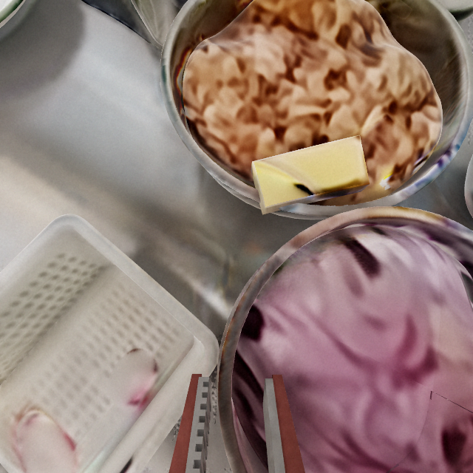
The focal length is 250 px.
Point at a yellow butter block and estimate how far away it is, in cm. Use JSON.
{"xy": [326, 177], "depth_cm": 16.6}
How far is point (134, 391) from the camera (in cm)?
21.9
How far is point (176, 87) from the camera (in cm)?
21.0
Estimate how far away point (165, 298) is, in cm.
16.9
